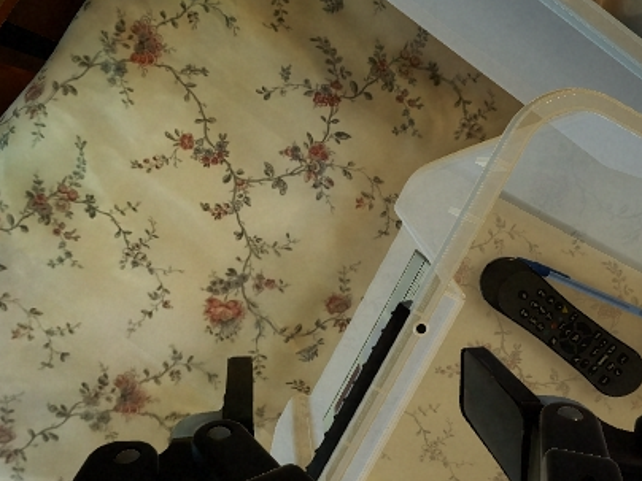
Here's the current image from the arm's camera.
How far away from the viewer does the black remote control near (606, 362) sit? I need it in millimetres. 552 mm
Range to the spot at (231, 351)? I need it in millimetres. 525 mm
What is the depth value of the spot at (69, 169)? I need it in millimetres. 485 mm
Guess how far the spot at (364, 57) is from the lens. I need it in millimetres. 485 mm
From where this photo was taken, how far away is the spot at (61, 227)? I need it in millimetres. 487 mm
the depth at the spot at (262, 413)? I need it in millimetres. 548 mm
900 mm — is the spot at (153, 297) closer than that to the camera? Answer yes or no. yes
